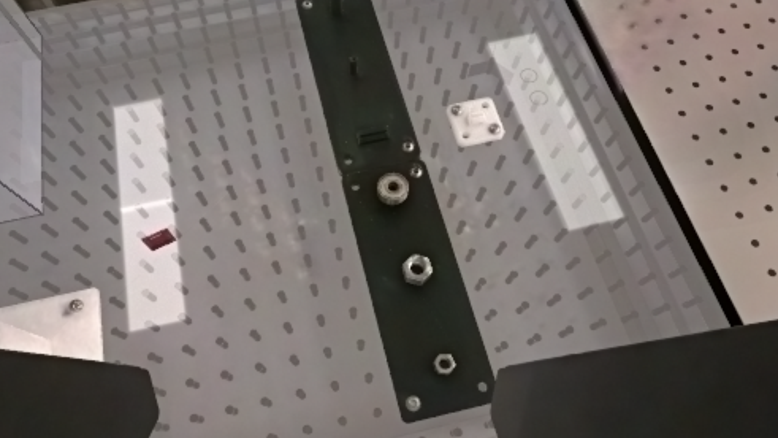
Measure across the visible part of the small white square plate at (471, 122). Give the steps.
Actual size: about 4.1 cm
Edge pixels: (451, 127), (498, 116)
Size in pixels = sqrt((498 - 451)^2 + (127 - 116)^2) = 48 px
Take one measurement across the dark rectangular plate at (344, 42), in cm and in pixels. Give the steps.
Actual size: about 7.0 cm
Edge pixels: (315, 80), (391, 61)
Size in pixels = sqrt((391 - 315)^2 + (80 - 61)^2) = 78 px
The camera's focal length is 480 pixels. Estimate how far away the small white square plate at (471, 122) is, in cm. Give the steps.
Distance = focal length * actual size / size in pixels = 480 * 4.1 / 48 = 41.0 cm
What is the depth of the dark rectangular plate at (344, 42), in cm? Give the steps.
Distance = focal length * actual size / size in pixels = 480 * 7.0 / 78 = 43.1 cm
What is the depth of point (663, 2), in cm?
45.1
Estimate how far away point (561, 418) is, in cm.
6.3
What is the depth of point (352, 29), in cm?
43.9
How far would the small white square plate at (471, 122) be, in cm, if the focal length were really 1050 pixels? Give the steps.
Distance = focal length * actual size / size in pixels = 1050 * 4.1 / 48 = 89.7 cm
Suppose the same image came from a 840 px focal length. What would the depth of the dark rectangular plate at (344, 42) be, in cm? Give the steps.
Distance = focal length * actual size / size in pixels = 840 * 7.0 / 78 = 75.4 cm
